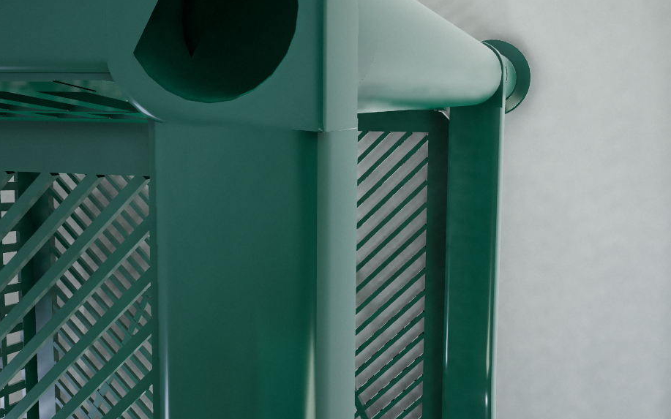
Say which is more distant from the camera: the green plastic rack at <249, 327> or the surface at <459, 144>.
A: the surface at <459, 144>
B: the green plastic rack at <249, 327>
=> A
Range to the surface at <186, 400>?
A: 13.8 centimeters
B: 8.1 centimeters
=> B
what depth is the surface at <280, 85> at
A: 10.9 centimeters
B: 7.5 centimeters
C: 5.1 centimeters
=> B
Which is the more faraway one, the surface at <40, 157> or the surface at <372, 357>?
A: the surface at <372, 357>
B: the surface at <40, 157>
=> A
From the camera, how far is the surface at <412, 9>?
A: 12.2 centimeters
B: 6.1 centimeters
=> A
